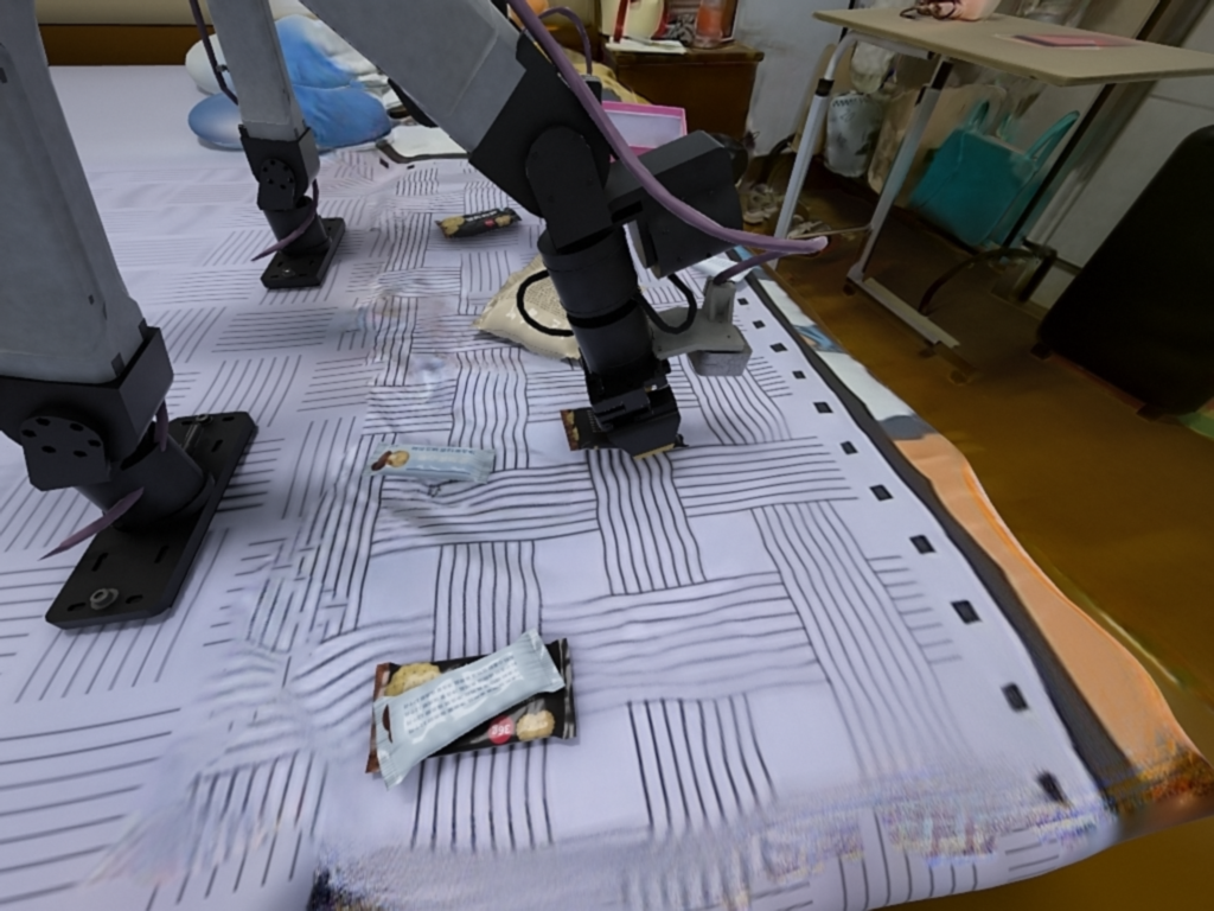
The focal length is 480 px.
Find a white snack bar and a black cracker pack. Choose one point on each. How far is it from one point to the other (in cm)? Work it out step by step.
White snack bar: pixel (455, 699), depth ≈ 27.5 cm
Black cracker pack: pixel (505, 216), depth ≈ 77.0 cm
Offset across the image ≈ 52.7 cm
Depth offset = 77.0 - 27.5 = 49.5 cm
Straight-line distance = √(offset across the image² + depth offset²) = √(52.7² + 49.5²) = 72.3 cm
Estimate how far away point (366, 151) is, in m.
1.026
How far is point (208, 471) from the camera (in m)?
0.392
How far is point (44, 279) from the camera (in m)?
0.242
